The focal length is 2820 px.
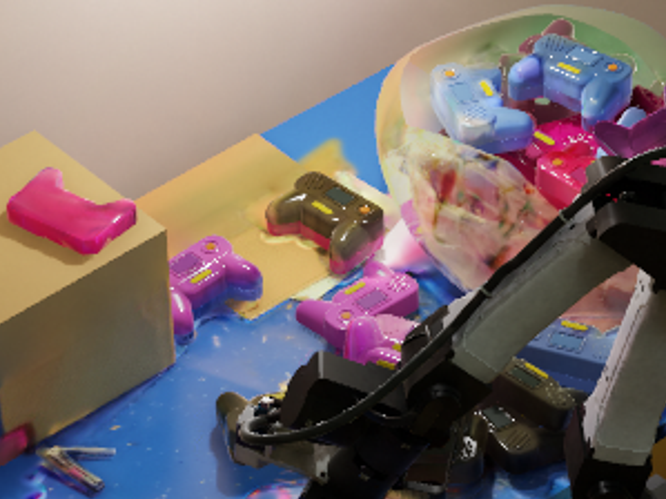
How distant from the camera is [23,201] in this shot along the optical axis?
267.2 cm

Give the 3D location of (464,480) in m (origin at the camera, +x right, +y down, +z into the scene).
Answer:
(0.122, 0.213, 2.612)

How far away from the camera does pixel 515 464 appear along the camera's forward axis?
263.7 centimetres

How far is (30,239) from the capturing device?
2654 mm

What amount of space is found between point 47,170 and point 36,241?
3.53 inches

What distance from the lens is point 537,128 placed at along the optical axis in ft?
9.519

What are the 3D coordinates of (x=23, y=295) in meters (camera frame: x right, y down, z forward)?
(-0.285, 0.042, 2.591)

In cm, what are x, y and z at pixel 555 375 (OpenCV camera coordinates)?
(21.5, 12.2, 273.1)

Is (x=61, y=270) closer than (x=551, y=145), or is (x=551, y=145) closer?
(x=61, y=270)

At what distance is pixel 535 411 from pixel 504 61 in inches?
18.38

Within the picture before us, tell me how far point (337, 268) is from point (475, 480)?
0.338 m

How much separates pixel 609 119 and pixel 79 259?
57.3 cm

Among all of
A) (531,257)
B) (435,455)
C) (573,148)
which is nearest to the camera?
(531,257)

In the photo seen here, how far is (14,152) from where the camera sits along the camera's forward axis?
9.051 feet

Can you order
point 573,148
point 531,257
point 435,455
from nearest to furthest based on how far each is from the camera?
point 531,257, point 435,455, point 573,148

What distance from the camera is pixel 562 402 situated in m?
2.655

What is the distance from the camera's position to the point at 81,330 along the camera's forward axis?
2.647 meters

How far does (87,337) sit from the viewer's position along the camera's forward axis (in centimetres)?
265.9

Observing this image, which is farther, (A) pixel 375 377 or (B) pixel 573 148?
(B) pixel 573 148

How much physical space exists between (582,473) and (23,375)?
54.0 cm

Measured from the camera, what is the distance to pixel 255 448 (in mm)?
2490

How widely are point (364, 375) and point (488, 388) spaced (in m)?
0.110

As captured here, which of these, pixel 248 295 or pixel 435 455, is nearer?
pixel 435 455
